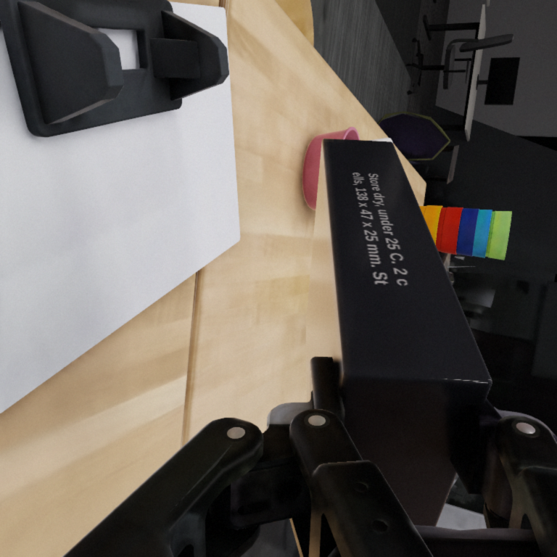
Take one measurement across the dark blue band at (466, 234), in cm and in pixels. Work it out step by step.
Physical size ~ 8.4 cm
Edge pixels: (463, 255), (470, 209)
Apparent size = sqrt((470 - 463)**2 + (255 - 209)**2) = 47 px
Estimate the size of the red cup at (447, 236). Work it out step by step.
Physical size ~ 8.4 cm
Edge pixels: (445, 253), (451, 207)
Apparent size = sqrt((451 - 445)**2 + (253 - 207)**2) = 46 px
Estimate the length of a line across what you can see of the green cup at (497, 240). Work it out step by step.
Physical size ~ 8.5 cm
Edge pixels: (495, 258), (502, 211)
Apparent size = sqrt((502 - 495)**2 + (258 - 211)**2) = 48 px
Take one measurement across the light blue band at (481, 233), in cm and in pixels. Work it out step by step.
Physical size ~ 8.5 cm
Edge pixels: (478, 256), (485, 209)
Apparent size = sqrt((485 - 478)**2 + (256 - 209)**2) = 48 px
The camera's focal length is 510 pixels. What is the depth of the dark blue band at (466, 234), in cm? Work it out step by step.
Distance from the camera = focal length * physical size / apparent size = 510 * 8.4 / 47 = 91.1 cm
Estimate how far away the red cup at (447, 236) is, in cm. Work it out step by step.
Distance from the camera = focal length * physical size / apparent size = 510 * 8.4 / 46 = 93.1 cm
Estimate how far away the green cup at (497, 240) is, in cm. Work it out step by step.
Distance from the camera = focal length * physical size / apparent size = 510 * 8.5 / 48 = 90.3 cm
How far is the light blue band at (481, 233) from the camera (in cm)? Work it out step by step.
Distance from the camera = focal length * physical size / apparent size = 510 * 8.5 / 48 = 90.3 cm
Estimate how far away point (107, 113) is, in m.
0.299
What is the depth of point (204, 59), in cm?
32.9
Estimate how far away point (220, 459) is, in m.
0.103
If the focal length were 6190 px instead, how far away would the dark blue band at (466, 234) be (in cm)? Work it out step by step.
Distance from the camera = focal length * physical size / apparent size = 6190 * 8.4 / 47 = 1106.3 cm
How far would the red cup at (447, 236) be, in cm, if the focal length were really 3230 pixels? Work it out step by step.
Distance from the camera = focal length * physical size / apparent size = 3230 * 8.4 / 46 = 589.8 cm
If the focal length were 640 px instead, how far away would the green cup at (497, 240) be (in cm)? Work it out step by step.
Distance from the camera = focal length * physical size / apparent size = 640 * 8.5 / 48 = 113.3 cm
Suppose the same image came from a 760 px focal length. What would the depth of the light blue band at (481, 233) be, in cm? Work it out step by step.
Distance from the camera = focal length * physical size / apparent size = 760 * 8.5 / 48 = 134.6 cm
